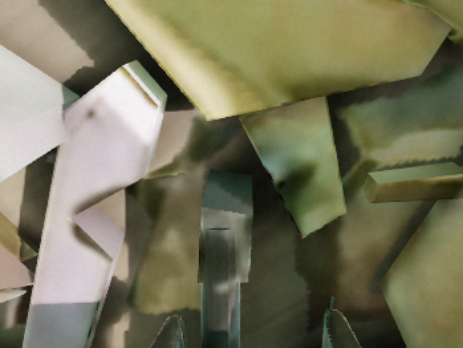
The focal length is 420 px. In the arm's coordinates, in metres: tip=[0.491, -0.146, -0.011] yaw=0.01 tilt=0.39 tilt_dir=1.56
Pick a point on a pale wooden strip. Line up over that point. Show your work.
Pale wooden strip: pixel (82, 270)
Going straight down, the gripper lands at: (256, 281)
Gap right in the image ≈ -0.048 m
Gap up in the image ≈ 0.013 m
Image right, in the arm's axes = (cos(yaw), sin(yaw)) = (cos(0.01), sin(0.01)) = (1.000, 0.010)
Image up, in the arm's axes = (-sin(yaw), cos(yaw)) = (-0.010, 1.000)
Move = gap right × image right + gap up × image up = -0.048 × (1.000, 0.010) + 0.013 × (-0.010, 1.000) = (-0.048, 0.013) m
Target = tip + move = (0.491, -0.146) + (-0.048, 0.013) = (0.443, -0.133) m
Distance to move = √((-0.048)² + 0.013²) = 0.050 m
Already lined up (within 0.02 m)? 0.050 ≥ 0.02, so no
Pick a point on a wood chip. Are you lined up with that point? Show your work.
Wood chip: pixel (313, 190)
Going straight down, the gripper lands at: (256, 281)
Gap right in the image ≈ 0.016 m
Gap up in the image ≈ 0.035 m
Image right, in the arm's axes = (cos(yaw), sin(yaw)) = (cos(0.01), sin(0.01)) = (1.000, 0.010)
Image up, in the arm's axes = (-sin(yaw), cos(yaw)) = (-0.010, 1.000)
Move = gap right × image right + gap up × image up = 0.016 × (1.000, 0.010) + 0.035 × (-0.010, 1.000) = (0.016, 0.035) m
Target = tip + move = (0.491, -0.146) + (0.016, 0.035) = (0.507, -0.111) m
Distance to move = √(0.016² + 0.035²) = 0.038 m
Lined up (within 0.02 m)? 0.038 ≥ 0.02, so no
